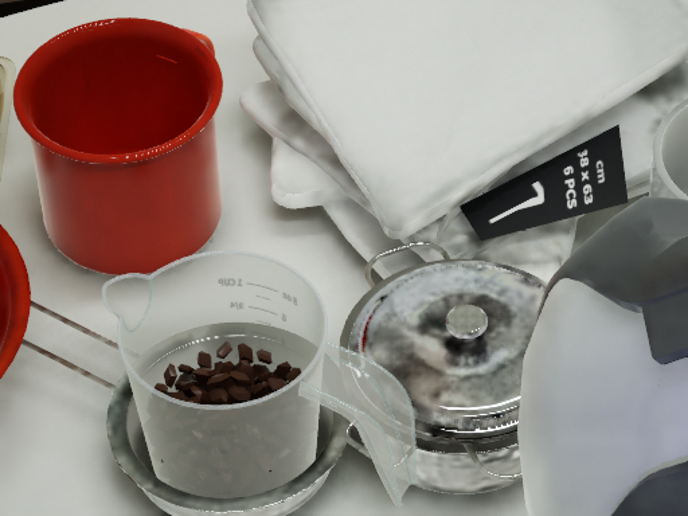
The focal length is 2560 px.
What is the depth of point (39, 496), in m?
1.06
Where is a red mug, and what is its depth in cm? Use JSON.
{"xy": [151, 100], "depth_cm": 116.6}
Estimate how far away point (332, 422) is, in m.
1.07
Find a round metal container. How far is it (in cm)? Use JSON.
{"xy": [352, 319], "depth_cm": 106.2}
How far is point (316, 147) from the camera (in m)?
1.15
